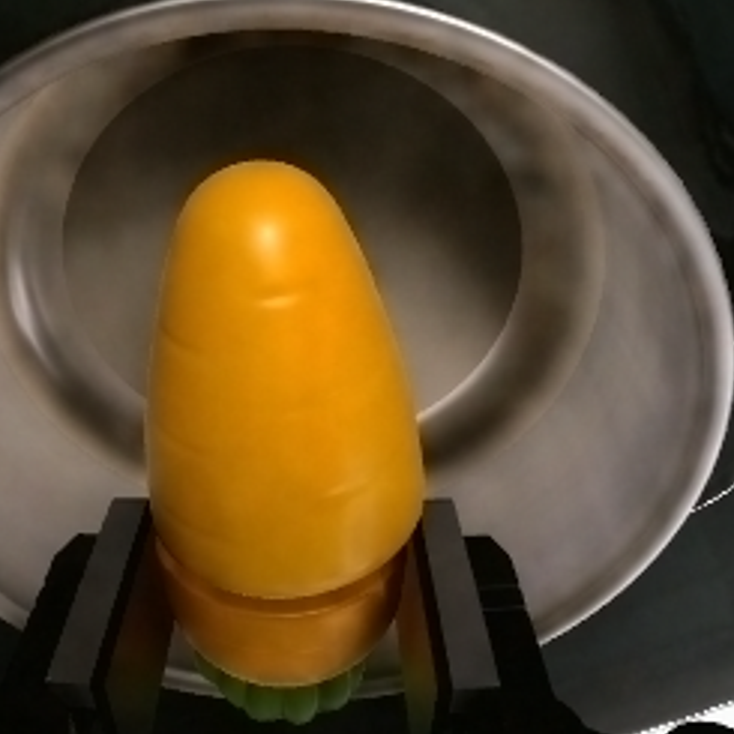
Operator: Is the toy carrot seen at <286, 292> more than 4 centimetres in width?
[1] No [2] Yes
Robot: 1
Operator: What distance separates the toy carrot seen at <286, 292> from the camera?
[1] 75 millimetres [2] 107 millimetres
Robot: 1
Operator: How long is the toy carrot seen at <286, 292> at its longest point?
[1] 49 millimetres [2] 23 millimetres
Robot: 1
